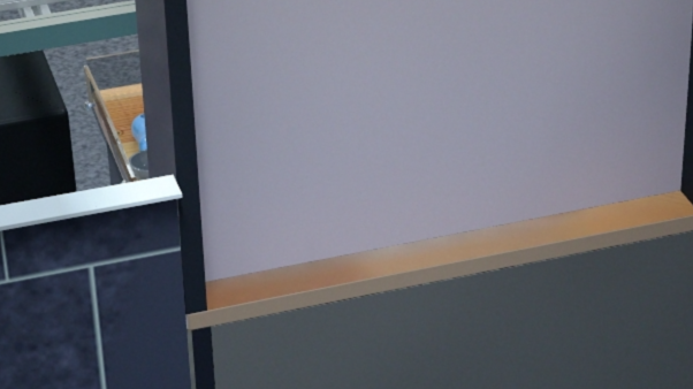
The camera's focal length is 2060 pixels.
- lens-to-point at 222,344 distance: 1.26 m
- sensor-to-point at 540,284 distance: 1.32 m
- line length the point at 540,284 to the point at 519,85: 0.13 m
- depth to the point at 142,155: 1.38 m
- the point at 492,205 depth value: 1.31 m
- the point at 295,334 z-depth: 1.28 m
